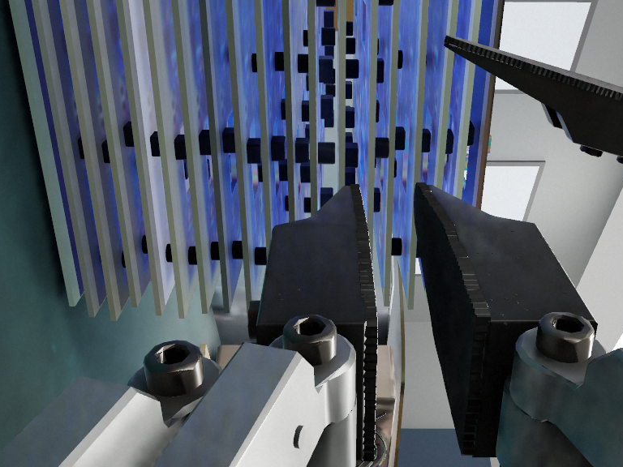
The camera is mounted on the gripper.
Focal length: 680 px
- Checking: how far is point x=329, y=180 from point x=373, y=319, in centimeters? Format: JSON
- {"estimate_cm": 40.5}
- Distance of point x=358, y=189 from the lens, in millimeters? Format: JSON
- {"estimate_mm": 125}
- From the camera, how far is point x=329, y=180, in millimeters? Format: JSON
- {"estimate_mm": 479}
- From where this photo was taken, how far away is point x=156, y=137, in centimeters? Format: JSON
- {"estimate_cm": 19.3}
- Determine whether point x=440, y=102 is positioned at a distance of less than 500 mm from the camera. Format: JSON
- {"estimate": true}
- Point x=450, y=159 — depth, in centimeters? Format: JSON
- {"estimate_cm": 21.0}
